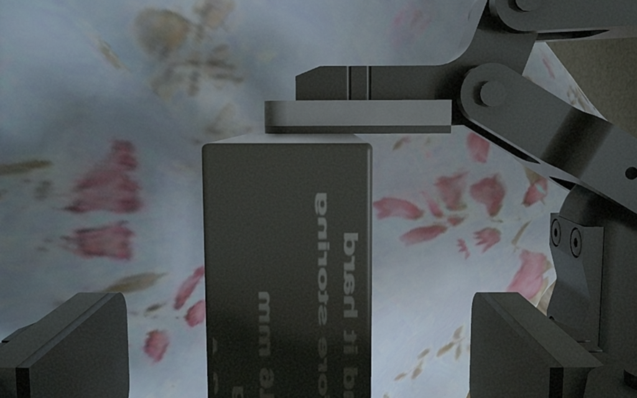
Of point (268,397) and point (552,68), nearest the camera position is point (268,397).
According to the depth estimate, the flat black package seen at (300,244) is 8.7 cm from the camera.
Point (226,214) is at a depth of 8.6 cm.
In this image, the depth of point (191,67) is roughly 24.6 cm.
